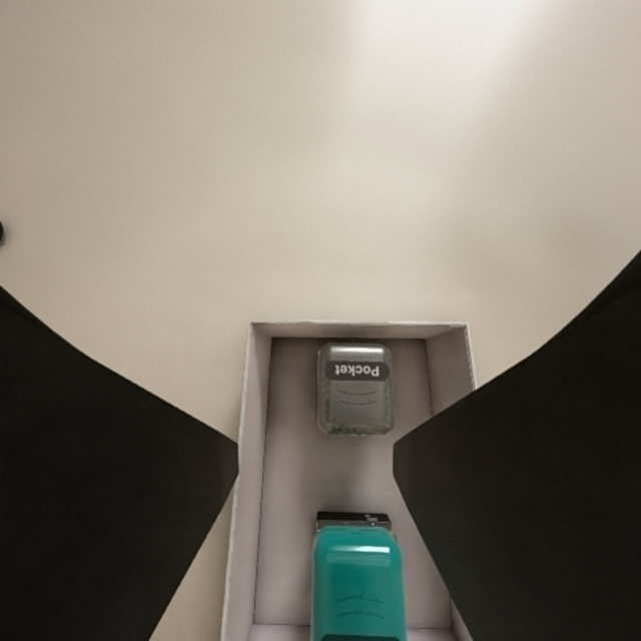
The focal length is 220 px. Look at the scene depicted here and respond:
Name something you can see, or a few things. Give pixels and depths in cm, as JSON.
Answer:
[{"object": "grey case", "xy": [341, 394], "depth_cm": 11.1}]

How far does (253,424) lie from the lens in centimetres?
11.9

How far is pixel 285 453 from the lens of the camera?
0.14 m

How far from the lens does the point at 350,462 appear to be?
0.14 metres

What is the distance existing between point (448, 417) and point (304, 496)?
131 millimetres

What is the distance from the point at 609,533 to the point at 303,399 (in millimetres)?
137

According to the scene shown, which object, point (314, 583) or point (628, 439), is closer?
point (628, 439)

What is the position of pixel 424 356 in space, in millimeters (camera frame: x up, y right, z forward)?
(-25, 73, 154)

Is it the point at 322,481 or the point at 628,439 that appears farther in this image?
the point at 322,481

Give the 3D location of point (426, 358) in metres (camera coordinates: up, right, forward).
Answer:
(-0.026, 0.074, 0.154)

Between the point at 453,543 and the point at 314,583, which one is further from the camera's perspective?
the point at 314,583

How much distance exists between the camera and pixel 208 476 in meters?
0.06

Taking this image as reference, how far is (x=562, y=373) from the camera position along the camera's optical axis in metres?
0.03

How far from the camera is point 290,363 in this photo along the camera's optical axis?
154 mm

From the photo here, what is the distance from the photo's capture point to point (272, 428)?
0.14 metres

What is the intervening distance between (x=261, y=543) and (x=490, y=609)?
14.1 cm

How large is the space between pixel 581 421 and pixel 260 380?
12.8 cm

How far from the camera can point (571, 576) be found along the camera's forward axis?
0.03 metres
